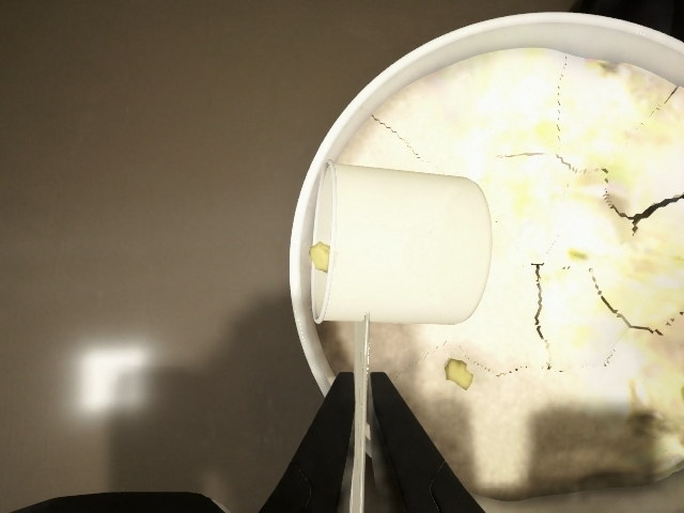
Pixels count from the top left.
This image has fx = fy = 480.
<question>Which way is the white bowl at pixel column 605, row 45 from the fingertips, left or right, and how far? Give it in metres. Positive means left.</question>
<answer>-0.085</answer>
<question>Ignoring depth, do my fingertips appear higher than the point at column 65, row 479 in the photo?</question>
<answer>yes</answer>
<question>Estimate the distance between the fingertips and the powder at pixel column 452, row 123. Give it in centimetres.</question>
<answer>9.7</answer>
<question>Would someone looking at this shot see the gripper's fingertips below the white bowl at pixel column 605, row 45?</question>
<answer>yes</answer>
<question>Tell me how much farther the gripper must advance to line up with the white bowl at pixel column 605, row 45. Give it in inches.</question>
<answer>3.2</answer>
